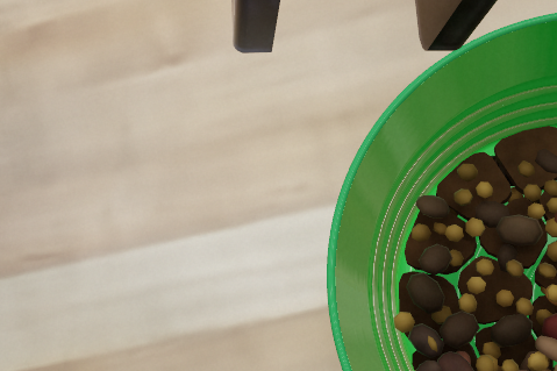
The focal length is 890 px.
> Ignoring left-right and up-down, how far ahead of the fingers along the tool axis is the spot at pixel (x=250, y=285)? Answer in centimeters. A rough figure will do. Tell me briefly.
9 centimetres in the pointing direction.
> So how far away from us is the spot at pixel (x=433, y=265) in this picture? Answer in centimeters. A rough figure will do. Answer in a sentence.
It's 22 centimetres away.
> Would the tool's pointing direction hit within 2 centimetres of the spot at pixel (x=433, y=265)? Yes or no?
No
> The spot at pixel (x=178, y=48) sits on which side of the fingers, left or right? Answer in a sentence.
I'm going with left.
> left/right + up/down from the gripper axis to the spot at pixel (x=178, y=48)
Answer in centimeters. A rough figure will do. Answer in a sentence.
Go 3 centimetres left and 3 centimetres up.
